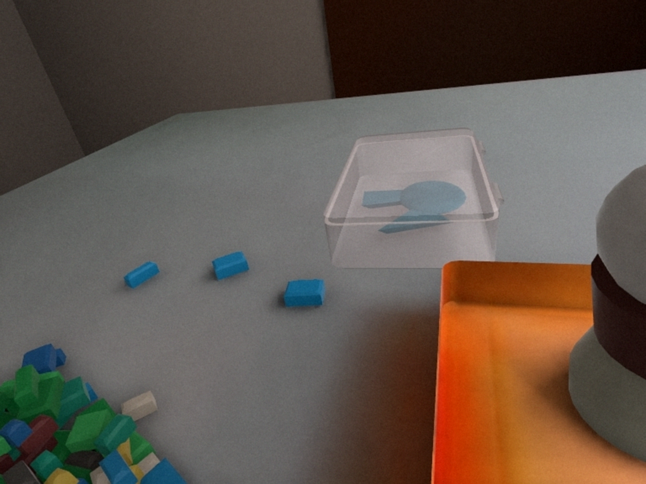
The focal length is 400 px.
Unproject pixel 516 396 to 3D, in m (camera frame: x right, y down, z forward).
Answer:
(0.049, 0.039, 0.101)

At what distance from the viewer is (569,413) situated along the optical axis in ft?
0.313

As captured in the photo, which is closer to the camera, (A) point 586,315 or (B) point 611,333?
(B) point 611,333

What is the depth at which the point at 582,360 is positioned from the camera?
92mm

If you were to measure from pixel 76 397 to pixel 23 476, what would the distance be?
0.100ft

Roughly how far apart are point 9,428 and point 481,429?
11.3 centimetres

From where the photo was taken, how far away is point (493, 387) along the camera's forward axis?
0.104m

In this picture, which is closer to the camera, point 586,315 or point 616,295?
point 616,295

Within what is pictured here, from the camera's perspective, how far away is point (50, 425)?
0.103 m

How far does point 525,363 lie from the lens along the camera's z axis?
0.109 m

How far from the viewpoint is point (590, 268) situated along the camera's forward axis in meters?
0.114

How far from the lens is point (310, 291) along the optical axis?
0.145 metres

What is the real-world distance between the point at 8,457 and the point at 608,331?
138 mm

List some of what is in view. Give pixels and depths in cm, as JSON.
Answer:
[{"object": "blue block", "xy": [19, 430], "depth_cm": 9.7}, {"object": "teal block", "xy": [115, 430], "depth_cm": 9.6}, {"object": "clear tray", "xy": [436, 207], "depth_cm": 13.9}]

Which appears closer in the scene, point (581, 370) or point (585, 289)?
point (581, 370)

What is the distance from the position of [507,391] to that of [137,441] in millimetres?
96

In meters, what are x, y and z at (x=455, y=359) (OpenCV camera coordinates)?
(0.038, 0.033, 0.114)

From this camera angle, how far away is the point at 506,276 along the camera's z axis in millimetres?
123
